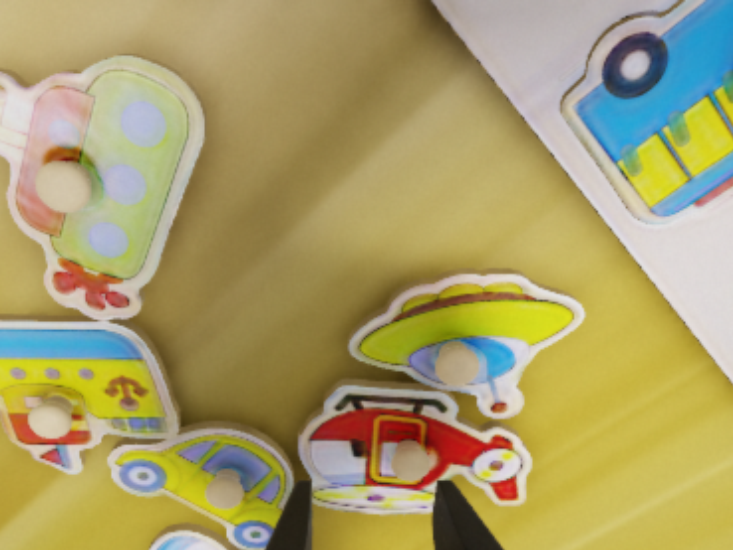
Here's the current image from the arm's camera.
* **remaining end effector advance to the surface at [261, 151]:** 2.1 inches
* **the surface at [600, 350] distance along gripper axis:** 2.1 inches
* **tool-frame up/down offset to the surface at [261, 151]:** 2.4 inches up
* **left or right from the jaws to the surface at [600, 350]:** Right
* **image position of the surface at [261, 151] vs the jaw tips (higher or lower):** Higher
